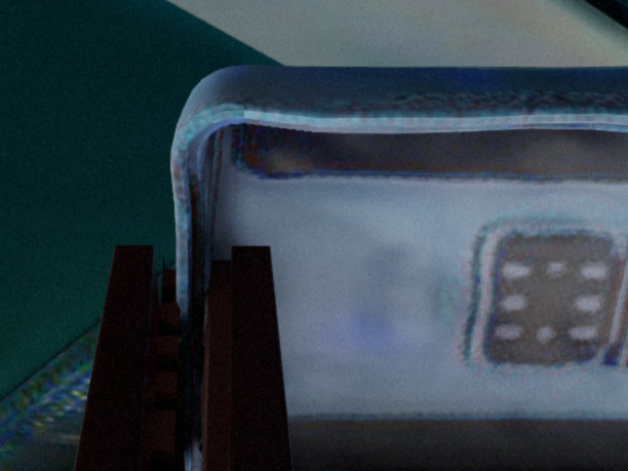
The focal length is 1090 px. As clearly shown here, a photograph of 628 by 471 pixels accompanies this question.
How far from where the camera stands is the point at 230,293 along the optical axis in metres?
0.11

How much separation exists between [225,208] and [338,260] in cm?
1.4

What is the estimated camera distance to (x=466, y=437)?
0.14m

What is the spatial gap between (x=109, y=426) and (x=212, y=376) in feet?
0.04

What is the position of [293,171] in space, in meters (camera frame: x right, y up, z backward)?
(-0.002, 0.007, -0.113)

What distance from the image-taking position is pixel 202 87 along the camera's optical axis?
0.10 metres

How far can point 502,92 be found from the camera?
97 millimetres

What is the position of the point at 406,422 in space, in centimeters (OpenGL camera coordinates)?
(1.1, -2.2, -13.4)

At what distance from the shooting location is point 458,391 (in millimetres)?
132

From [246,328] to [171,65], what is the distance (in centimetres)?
9.3

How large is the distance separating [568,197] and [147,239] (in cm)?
12.3

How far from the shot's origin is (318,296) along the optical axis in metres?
0.12

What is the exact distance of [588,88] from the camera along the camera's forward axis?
9.9 centimetres

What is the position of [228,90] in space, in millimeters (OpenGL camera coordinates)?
(-8, 13, -96)

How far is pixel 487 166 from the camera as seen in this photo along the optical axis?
0.12 metres

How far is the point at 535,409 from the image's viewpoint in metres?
0.13

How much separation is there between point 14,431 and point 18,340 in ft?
0.13
